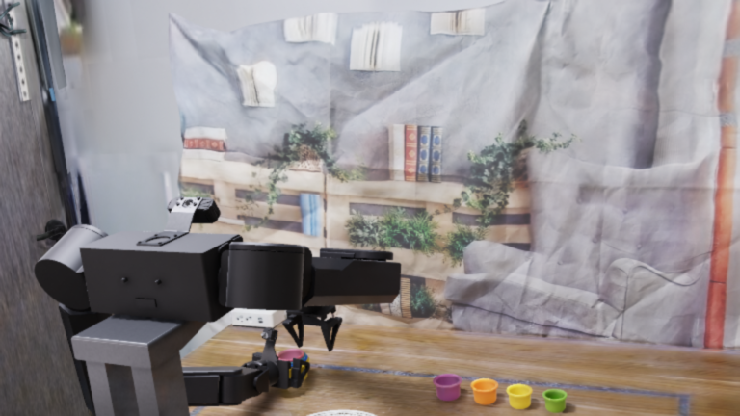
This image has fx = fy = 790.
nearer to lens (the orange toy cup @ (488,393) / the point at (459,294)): The orange toy cup @ (488,393).
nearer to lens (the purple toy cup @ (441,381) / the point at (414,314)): The purple toy cup @ (441,381).
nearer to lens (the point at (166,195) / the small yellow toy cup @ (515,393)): The small yellow toy cup @ (515,393).
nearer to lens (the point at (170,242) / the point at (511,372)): The point at (170,242).
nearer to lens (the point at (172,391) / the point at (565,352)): The point at (172,391).
